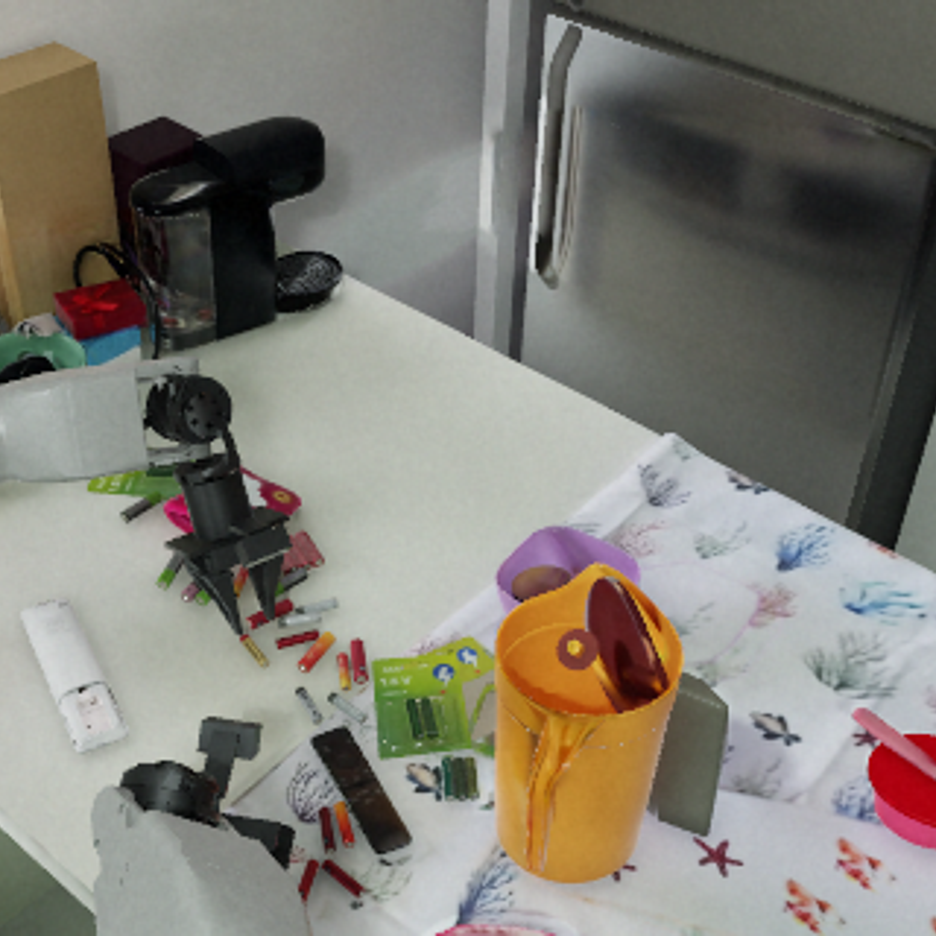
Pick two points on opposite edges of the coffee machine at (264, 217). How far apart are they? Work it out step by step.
Actual size ≈ 25.1 cm
Edge pixels: (239, 125), (291, 315)
Size in the image = √((291 − 239)² + (315 − 125)²) = 197 px
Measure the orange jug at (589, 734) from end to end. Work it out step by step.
Actual size ≈ 26.4 cm
Edge pixels: (589, 567), (589, 882)
Size in the image = 882 − 567 = 315 px
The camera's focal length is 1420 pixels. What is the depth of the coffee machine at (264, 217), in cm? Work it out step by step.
Depth = focal length × actual size ÷ size in the image = 1420 × 25.1 ÷ 197 = 180.9 cm
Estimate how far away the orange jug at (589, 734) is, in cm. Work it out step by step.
Depth = focal length × actual size ÷ size in the image = 1420 × 26.4 ÷ 315 = 119.0 cm
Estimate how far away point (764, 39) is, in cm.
201.4
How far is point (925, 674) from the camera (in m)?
1.41
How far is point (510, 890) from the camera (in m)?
1.19
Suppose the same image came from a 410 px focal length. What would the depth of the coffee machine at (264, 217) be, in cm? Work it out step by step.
Depth = focal length × actual size ÷ size in the image = 410 × 25.1 ÷ 197 = 52.2 cm
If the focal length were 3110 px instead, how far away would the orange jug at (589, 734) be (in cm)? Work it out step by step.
Depth = focal length × actual size ÷ size in the image = 3110 × 26.4 ÷ 315 = 260.6 cm
